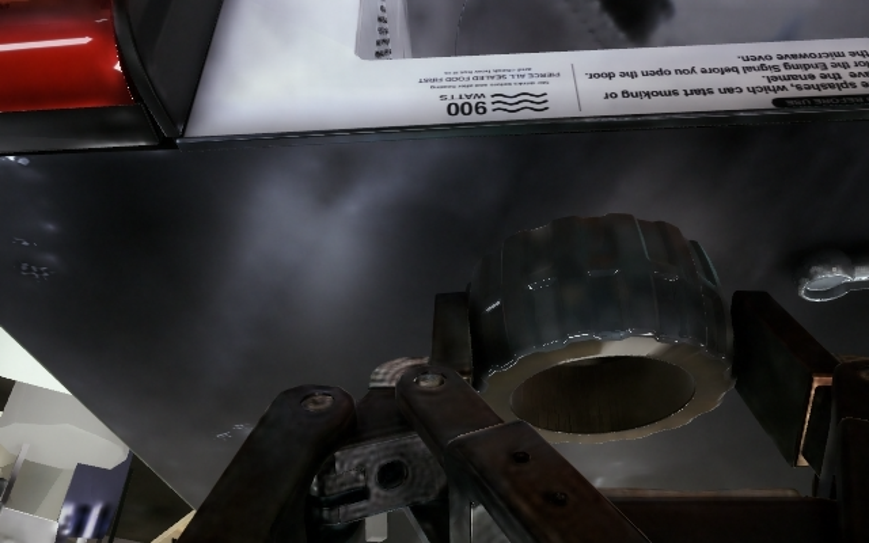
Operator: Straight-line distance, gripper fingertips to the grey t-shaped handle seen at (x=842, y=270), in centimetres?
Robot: approx. 9.4 centimetres
